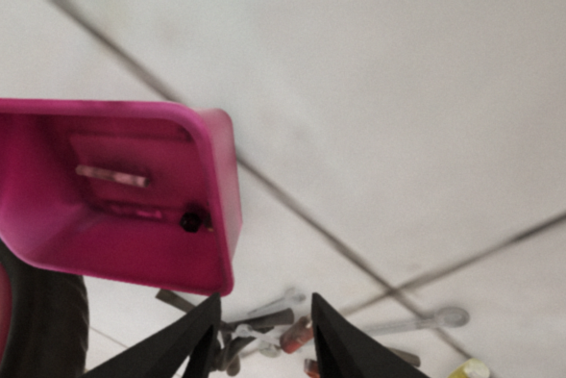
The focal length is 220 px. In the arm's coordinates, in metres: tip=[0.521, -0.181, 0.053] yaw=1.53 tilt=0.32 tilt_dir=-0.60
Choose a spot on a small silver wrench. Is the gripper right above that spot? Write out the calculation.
Small silver wrench: pixel (288, 293)
Going straight down, the gripper lands at: (287, 211)
Offset right in the picture ≈ 0.005 m
Offset up in the picture ≈ -0.098 m
Picture right, in the arm's axes = (cos(yaw), sin(yaw)) = (cos(1.53), sin(1.53)) = (0.041, 0.999)
Picture up, in the arm's axes = (-sin(yaw), cos(yaw)) = (-0.999, 0.041)
Move = offset right × picture right + offset up × picture up = 0.005 × (0.041, 0.999) + (-0.098) × (-0.999, 0.041) = (0.098, 0.001) m
Target = tip + move = (0.521, -0.181) + (0.098, 0.001) = (0.619, -0.180) m
Length of the move = √(0.098² + 0.001²) = 0.098 m
Lined up (within 0.02 m)? 0.098 ≥ 0.02, so no
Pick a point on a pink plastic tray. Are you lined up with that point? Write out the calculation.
Pink plastic tray: pixel (105, 210)
Going straight down, the gripper lands at: (287, 211)
Offset right in the picture ≈ -0.183 m
Offset up in the picture ≈ -0.019 m
Picture right, in the arm's axes = (cos(yaw), sin(yaw)) = (cos(1.53), sin(1.53)) = (0.041, 0.999)
Picture up, in the arm's axes = (-sin(yaw), cos(yaw)) = (-0.999, 0.041)
Move = offset right × picture right + offset up × picture up = -0.183 × (0.041, 0.999) + (-0.019) × (-0.999, 0.041) = (0.011, -0.184) m
Target = tip + move = (0.521, -0.181) + (0.011, -0.184) = (0.532, -0.365) m
Length of the move = √(0.011² + (-0.184)²) = 0.184 m
Lined up (within 0.02 m)? 0.184 ≥ 0.02, so no
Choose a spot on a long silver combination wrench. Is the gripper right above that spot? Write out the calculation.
Long silver combination wrench: pixel (445, 310)
Going straight down, the gripper lands at: (287, 211)
Offset right in the picture ≈ 0.151 m
Offset up in the picture ≈ -0.089 m
Picture right, in the arm's axes = (cos(yaw), sin(yaw)) = (cos(1.53), sin(1.53)) = (0.041, 0.999)
Picture up, in the arm's axes = (-sin(yaw), cos(yaw)) = (-0.999, 0.041)
Move = offset right × picture right + offset up × picture up = 0.151 × (0.041, 0.999) + (-0.089) × (-0.999, 0.041) = (0.095, 0.147) m
Target = tip + move = (0.521, -0.181) + (0.095, 0.147) = (0.616, -0.034) m
Length of the move = √(0.095² + 0.147²) = 0.175 m
Lined up (within 0.02 m)? 0.175 ≥ 0.02, so no
